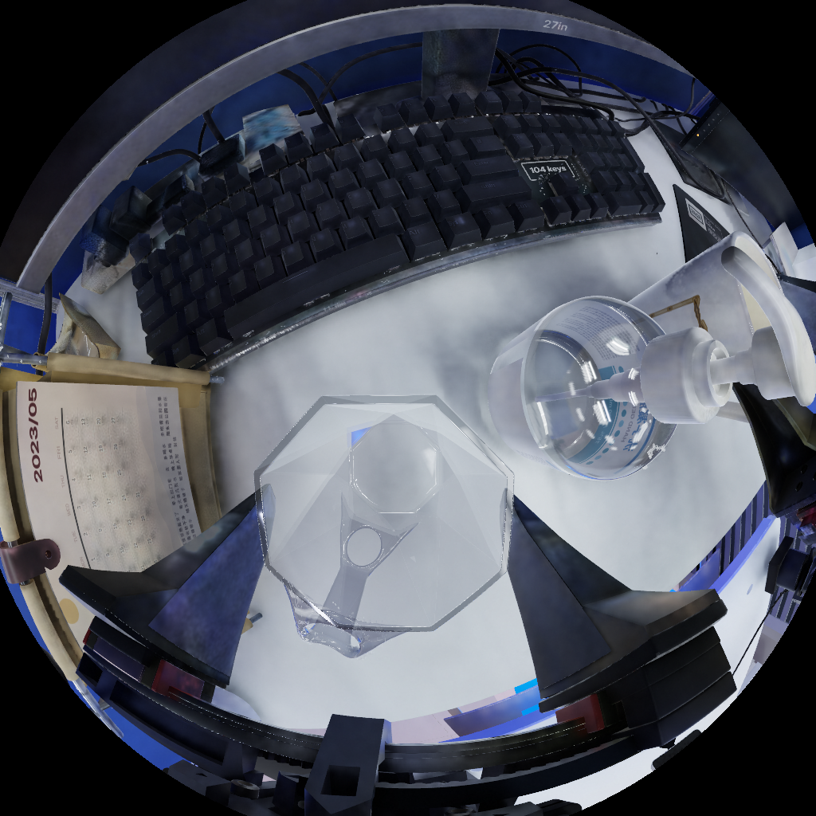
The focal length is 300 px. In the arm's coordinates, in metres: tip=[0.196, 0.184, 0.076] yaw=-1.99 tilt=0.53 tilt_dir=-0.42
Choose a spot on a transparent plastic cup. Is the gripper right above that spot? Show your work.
Transparent plastic cup: at (389, 478)
Going straight down, the gripper lands at: (393, 467)
Offset right in the image ~ -0.003 m
Offset up in the image ~ -0.007 m
Image right, in the arm's axes = (cos(yaw), sin(yaw)) = (cos(-1.99), sin(-1.99)) = (-0.407, -0.913)
Image up, in the arm's axes = (-sin(yaw), cos(yaw)) = (0.913, -0.407)
Move = offset right * image right + offset up * image up = -0.003 * (-0.407, -0.913) + (-0.007) * (0.913, -0.407) = (-0.005, 0.006) m
New position = tip + move = (0.196, 0.184) + (-0.005, 0.006) = (0.191, 0.190) m
Distance to move = sqrt((-0.005)**2 + 0.006**2) = 0.008 m
Lined up (within 0.02 m)? 0.008 < 0.02, so yes
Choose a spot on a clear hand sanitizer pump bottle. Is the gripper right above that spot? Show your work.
Clear hand sanitizer pump bottle: at (592, 374)
Going straight down, the gripper lands at: (393, 467)
Offset right in the image ~ 0.072 m
Offset up in the image ~ 0.045 m
Image right, in the arm's axes = (cos(yaw), sin(yaw)) = (cos(-1.99), sin(-1.99)) = (-0.407, -0.913)
Image up, in the arm's axes = (-sin(yaw), cos(yaw)) = (0.913, -0.407)
Move = offset right * image right + offset up * image up = 0.072 * (-0.407, -0.913) + 0.045 * (0.913, -0.407) = (0.012, -0.084) m
New position = tip + move = (0.196, 0.184) + (0.012, -0.084) = (0.208, 0.100) m
Distance to move = sqrt(0.012**2 + (-0.084)**2) = 0.085 m
Lined up (within 0.02 m)? 0.085 >= 0.02, so no
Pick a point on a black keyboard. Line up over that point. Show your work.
Black keyboard: at (233, 291)
Going straight down, the gripper lands at: (393, 467)
Offset right in the image ~ -0.096 m
Offset up in the image ~ 0.104 m
Image right, in the arm's axes = (cos(yaw), sin(yaw)) = (cos(-1.99), sin(-1.99)) = (-0.407, -0.913)
Image up, in the arm's axes = (-sin(yaw), cos(yaw)) = (0.913, -0.407)
Move = offset right * image right + offset up * image up = -0.096 * (-0.407, -0.913) + 0.104 * (0.913, -0.407) = (0.134, 0.045) m
New position = tip + move = (0.196, 0.184) + (0.134, 0.045) = (0.330, 0.229) m
Distance to move = sqrt(0.134**2 + 0.045**2) = 0.141 m
Lined up before moving (within 0.02 m)? 0.141 >= 0.02, so no
